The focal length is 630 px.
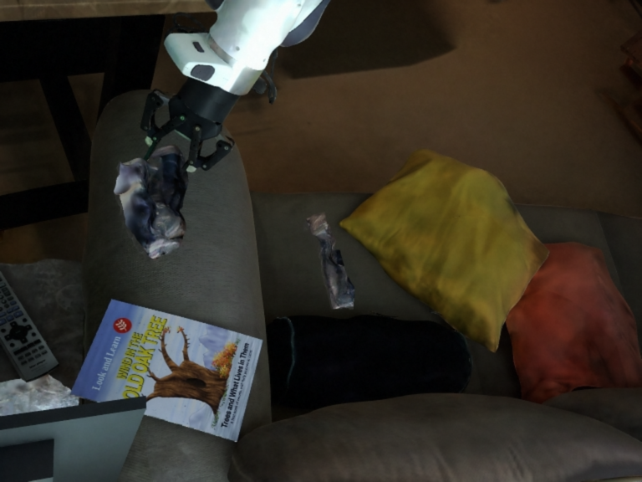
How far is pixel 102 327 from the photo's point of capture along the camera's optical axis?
876 mm

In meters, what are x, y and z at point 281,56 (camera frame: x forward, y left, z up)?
(2.280, 0.143, 0.663)

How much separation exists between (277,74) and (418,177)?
960 mm

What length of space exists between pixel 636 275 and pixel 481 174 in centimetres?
60.1

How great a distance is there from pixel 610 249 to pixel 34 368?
58.58 inches

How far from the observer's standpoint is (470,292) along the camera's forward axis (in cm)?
134.6

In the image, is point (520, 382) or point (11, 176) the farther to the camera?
point (11, 176)

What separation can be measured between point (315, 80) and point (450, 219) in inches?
42.17

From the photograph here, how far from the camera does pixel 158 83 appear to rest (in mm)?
2012

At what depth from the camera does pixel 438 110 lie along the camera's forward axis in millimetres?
2472

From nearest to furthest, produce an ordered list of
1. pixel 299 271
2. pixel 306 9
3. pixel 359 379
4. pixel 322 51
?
pixel 306 9 < pixel 359 379 < pixel 299 271 < pixel 322 51

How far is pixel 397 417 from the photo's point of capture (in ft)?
3.12

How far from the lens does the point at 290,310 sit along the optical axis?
1.29 meters

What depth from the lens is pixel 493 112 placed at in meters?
2.60

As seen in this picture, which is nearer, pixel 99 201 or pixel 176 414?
pixel 176 414

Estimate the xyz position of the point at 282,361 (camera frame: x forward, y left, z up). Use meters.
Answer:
(1.098, 0.067, -0.209)

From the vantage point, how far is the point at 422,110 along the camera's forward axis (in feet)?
7.99
